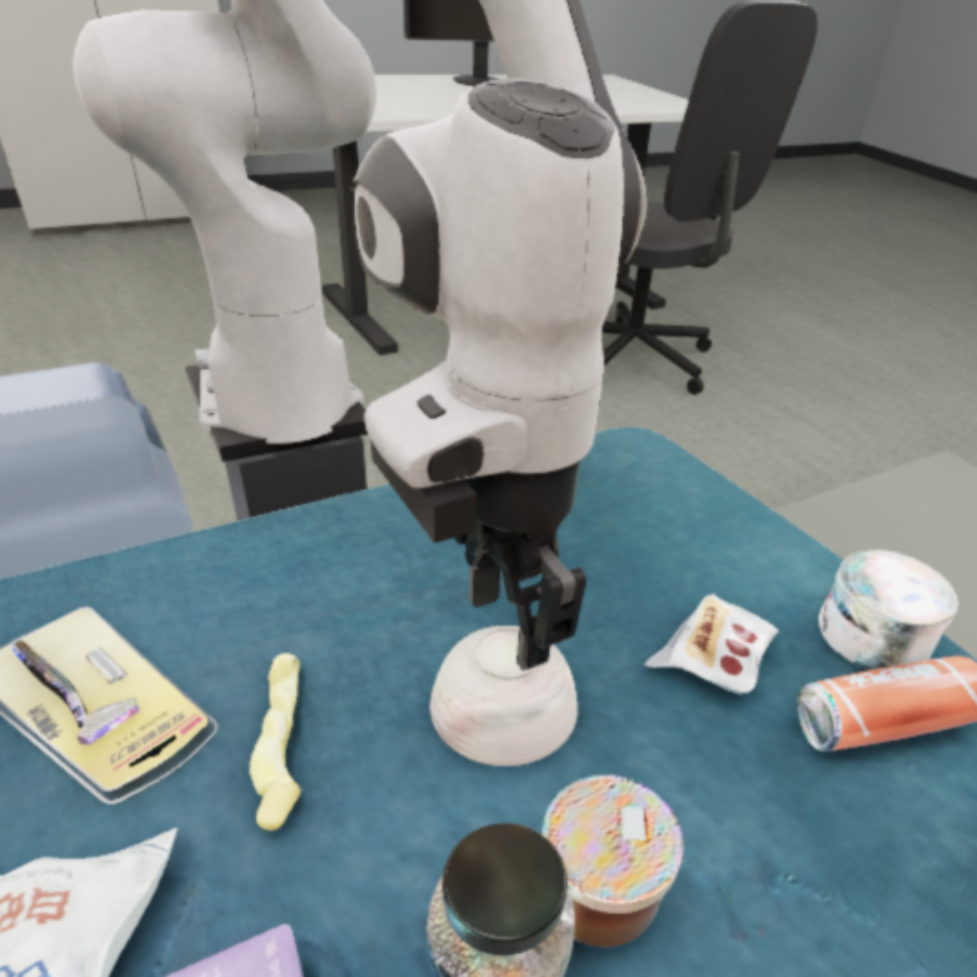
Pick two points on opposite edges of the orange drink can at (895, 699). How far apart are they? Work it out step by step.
Physical span ≈ 5.5 cm
Opposite edges: (889, 667), (902, 738)
Apparent span = √((902 - 889)² + (738 - 667)²) = 72 px
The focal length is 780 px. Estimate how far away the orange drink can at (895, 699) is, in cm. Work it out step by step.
Distance = focal length · physical span / apparent span = 780 · 5.5 / 72 = 59.6 cm
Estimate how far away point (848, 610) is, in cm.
68.2
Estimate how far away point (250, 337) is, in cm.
80.8
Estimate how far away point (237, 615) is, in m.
0.680
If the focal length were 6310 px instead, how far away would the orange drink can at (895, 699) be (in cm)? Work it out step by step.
Distance = focal length · physical span / apparent span = 6310 · 5.5 / 72 = 482.0 cm
